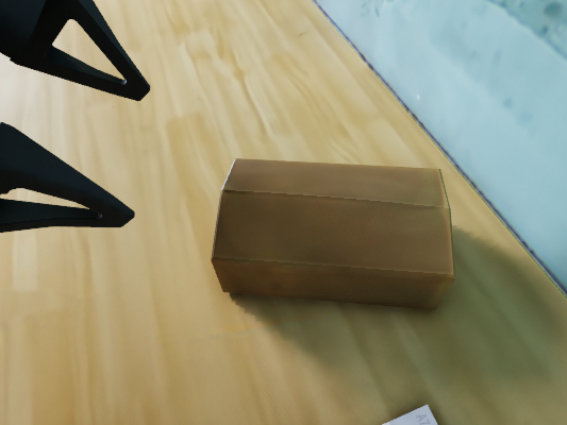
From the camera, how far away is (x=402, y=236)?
0.835ft

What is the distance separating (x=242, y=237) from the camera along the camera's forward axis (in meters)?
0.261

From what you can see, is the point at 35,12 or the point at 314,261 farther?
the point at 314,261

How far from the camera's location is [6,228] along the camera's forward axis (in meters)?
0.194

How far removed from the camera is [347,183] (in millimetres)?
278

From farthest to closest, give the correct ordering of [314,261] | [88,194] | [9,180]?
[314,261]
[88,194]
[9,180]

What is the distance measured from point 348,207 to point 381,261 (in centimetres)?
4.0

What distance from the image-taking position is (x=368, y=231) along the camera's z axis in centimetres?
25.7

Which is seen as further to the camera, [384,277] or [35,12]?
[384,277]

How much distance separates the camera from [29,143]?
16.5 cm

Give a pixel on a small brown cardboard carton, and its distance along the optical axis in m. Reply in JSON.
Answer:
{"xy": [289, 203], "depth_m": 0.266}

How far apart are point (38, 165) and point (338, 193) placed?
0.555 ft

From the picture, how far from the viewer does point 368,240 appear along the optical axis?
255 mm

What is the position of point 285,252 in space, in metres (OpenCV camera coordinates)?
(0.002, 0.025, 0.256)

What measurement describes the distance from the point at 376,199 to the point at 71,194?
174mm

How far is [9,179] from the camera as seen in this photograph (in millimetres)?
158

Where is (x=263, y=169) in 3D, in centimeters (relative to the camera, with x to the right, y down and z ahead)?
(-1.4, -3.0, 29.2)

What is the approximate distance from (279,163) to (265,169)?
1.3 cm
